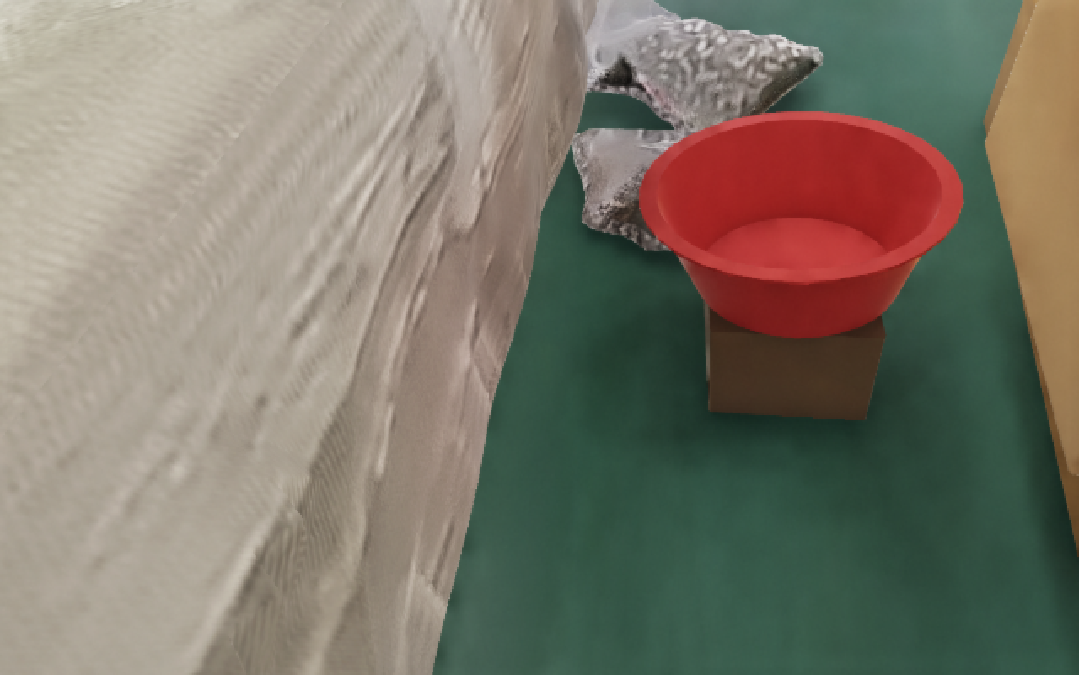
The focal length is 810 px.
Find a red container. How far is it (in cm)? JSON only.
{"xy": [767, 243], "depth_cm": 46.8}
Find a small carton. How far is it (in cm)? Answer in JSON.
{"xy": [744, 382], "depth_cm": 45.8}
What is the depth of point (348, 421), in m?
0.280
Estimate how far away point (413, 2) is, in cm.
29.9
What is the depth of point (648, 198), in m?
0.422
